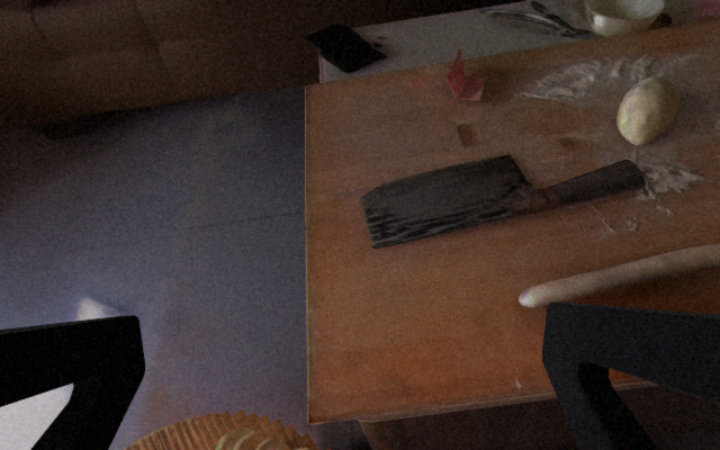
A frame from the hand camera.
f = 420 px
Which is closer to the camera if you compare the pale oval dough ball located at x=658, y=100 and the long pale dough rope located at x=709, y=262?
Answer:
The long pale dough rope, I think.
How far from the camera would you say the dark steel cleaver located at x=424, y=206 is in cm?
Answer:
I'd estimate 46.2 cm.
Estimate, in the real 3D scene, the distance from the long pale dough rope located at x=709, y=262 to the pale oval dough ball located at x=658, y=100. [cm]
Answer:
Around 21.0 cm, point to point.
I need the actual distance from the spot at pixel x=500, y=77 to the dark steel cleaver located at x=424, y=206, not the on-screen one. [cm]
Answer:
About 27.2 cm apart.
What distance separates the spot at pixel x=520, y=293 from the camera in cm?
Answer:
38.8 cm.
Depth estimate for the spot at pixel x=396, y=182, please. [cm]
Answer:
49.4 cm.
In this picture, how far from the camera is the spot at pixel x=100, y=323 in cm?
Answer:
It's roughly 7.7 cm from the lens.
